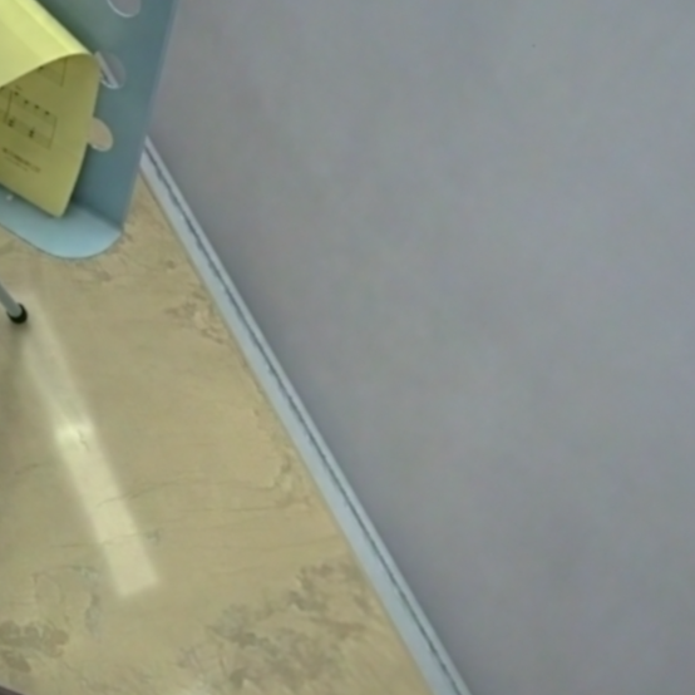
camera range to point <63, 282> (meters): 1.047
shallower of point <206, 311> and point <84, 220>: point <84, 220>
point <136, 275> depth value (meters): 1.086
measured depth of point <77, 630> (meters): 0.821
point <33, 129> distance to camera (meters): 0.516
